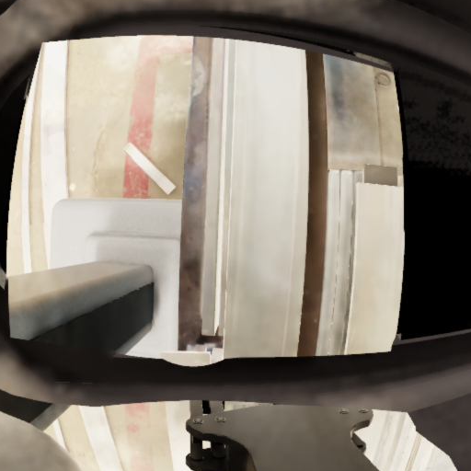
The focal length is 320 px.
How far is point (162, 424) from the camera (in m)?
1.14
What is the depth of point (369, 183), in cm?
21.3
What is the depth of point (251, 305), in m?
0.19
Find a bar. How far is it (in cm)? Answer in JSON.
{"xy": [338, 319], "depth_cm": 23.2}
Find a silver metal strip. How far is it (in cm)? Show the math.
Pixel: (280, 206)
Endpoints: (230, 199), (308, 202)
Span in the image = √((308 - 230)² + (202 - 199)²) = 78 px
True span ≈ 4.8 cm
Depth = focal length × true span / span in the image = 320 × 4.8 / 78 = 19.7 cm
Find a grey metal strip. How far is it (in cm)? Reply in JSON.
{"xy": [373, 172], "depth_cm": 21.2}
